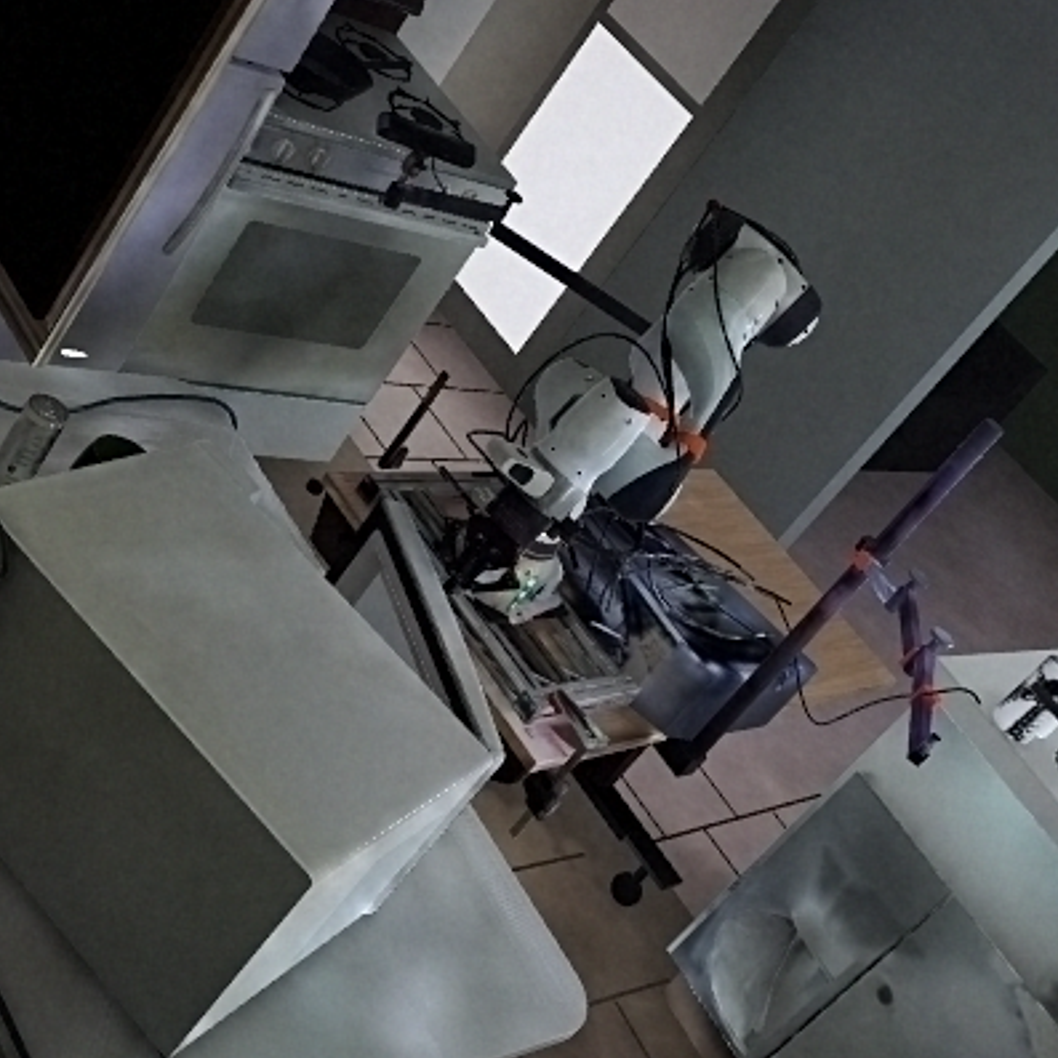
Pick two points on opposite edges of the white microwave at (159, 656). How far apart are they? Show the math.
Physical size ~ 57.3 cm
Edges: (84, 466), (284, 972)
Apparent size = sqrt((284 - 84)**2 + (972 - 466)**2) = 544 px
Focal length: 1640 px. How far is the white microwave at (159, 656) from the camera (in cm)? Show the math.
Distance = focal length * physical size / apparent size = 1640 * 57.3 / 544 = 172.7 cm
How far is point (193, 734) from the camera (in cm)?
155.9
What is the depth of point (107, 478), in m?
1.79
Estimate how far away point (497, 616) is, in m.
2.54
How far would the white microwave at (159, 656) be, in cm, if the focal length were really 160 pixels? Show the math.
Distance = focal length * physical size / apparent size = 160 * 57.3 / 544 = 16.9 cm
